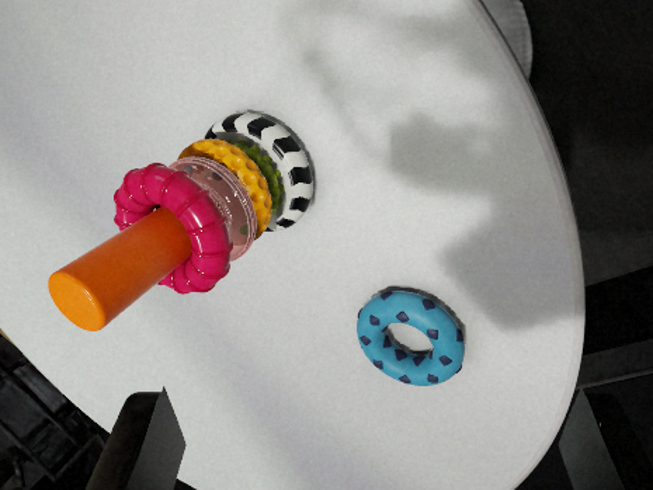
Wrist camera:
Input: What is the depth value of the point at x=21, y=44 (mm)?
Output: 481
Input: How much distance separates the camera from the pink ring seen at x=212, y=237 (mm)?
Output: 315
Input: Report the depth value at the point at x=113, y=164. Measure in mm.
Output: 514
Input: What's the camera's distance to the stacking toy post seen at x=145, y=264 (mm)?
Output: 299
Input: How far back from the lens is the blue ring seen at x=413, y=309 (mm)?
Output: 398
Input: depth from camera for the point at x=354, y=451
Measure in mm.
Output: 585
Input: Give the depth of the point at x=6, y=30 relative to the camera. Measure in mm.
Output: 481
